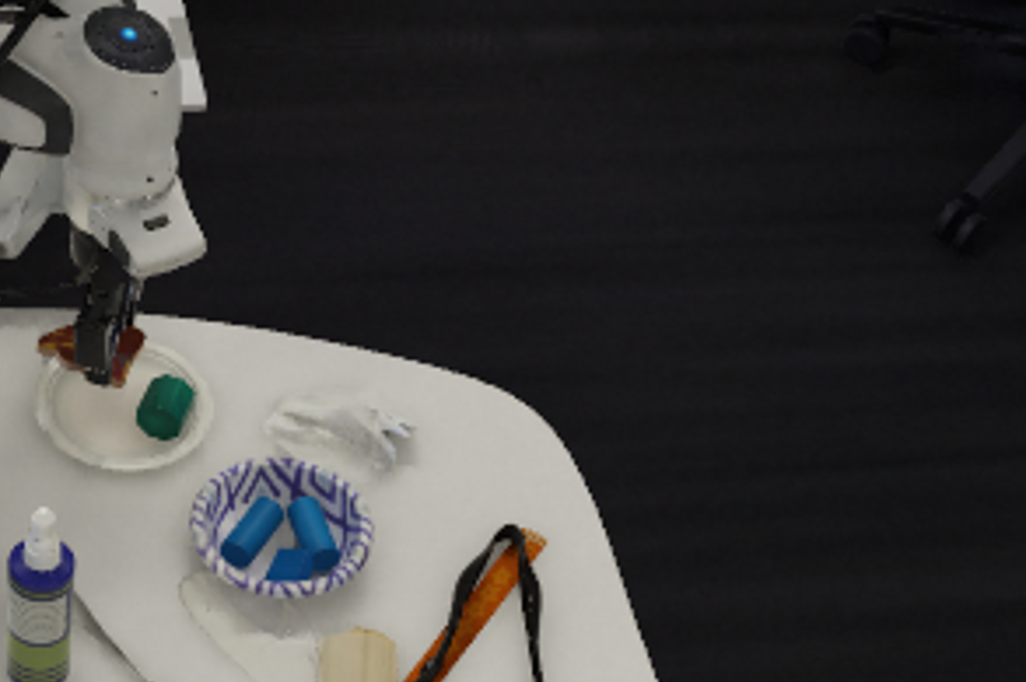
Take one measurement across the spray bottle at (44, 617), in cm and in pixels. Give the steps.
Physical span ≈ 5.0 cm
Edge pixels: (7, 617), (73, 617)
Span in pixels = 73 - 7 = 66 px
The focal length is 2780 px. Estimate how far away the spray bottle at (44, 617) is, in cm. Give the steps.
Distance from the camera = focal length × physical span / span in pixels = 2780 × 5.0 / 66 = 210.6 cm
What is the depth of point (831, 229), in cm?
381.1
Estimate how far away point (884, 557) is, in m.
3.446
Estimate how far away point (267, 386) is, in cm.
244.0
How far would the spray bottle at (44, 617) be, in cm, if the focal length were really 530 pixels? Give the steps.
Distance from the camera = focal length × physical span / span in pixels = 530 × 5.0 / 66 = 40.2 cm
